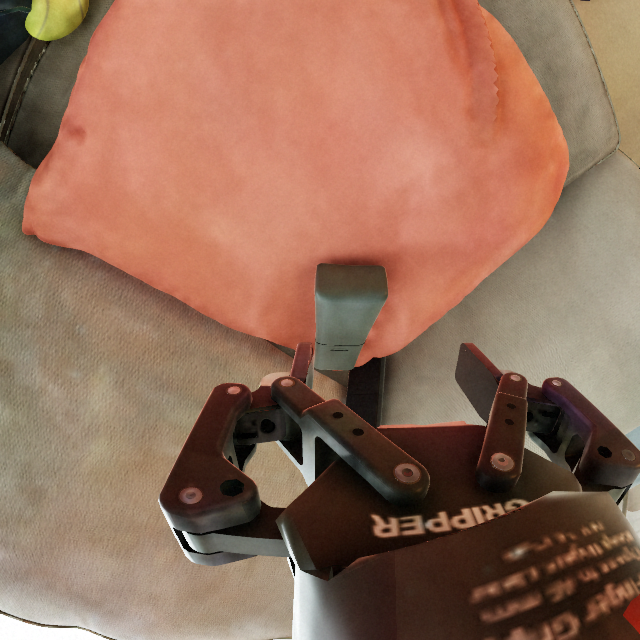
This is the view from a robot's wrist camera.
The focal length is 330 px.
Move the end effector until it points at the surface at column 125, row 416 — how far in each direction, sideways and vertical in meters? Leave out the unit. Positive means left and up. [0.199, -0.084]
How far am I from the surface at column 69, row 133, measured at the fingertips in meters? Leave out the unit. 0.236
Is the target, the surface at column 183, row 259, left or right of where the fingers are? left
How far should the fingers shift up or down, in the wrist frame, to be in line with the surface at column 183, row 259 in meters? Leave out the unit. Count up as positive. 0.043
Would the hand remain short of the surface at column 125, row 416 following a 0.02 meters forward move along its axis? yep
Approach-axis distance from fingertips to the surface at column 183, row 259, please. In meters, please. Leave out the unit. 0.043
